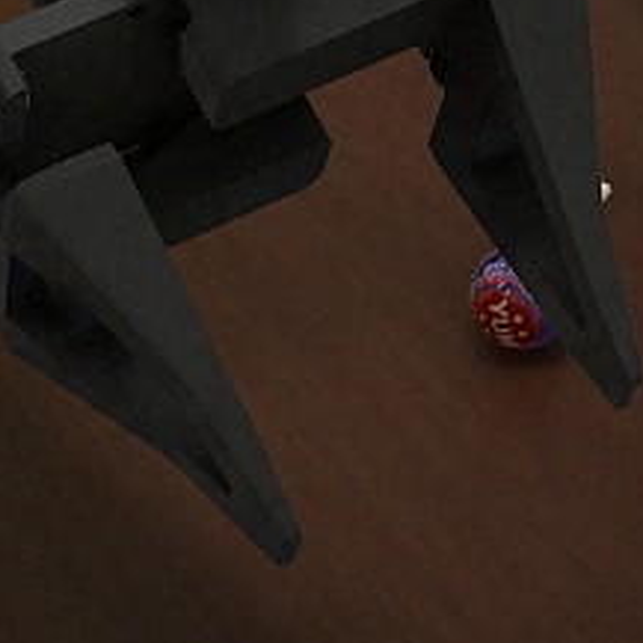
camera-to-point [428, 256] distance ... 94 cm
depth of point [51, 431] ... 88 cm
sensor-to-point [143, 45] distance ... 67 cm
estimated depth of point [623, 448] ... 88 cm
point [114, 342] distance to camera ... 68 cm
camera depth of point [605, 265] ... 66 cm
point [374, 306] depth (from camera) ... 92 cm
true distance point [51, 431] to point [114, 342] ... 21 cm
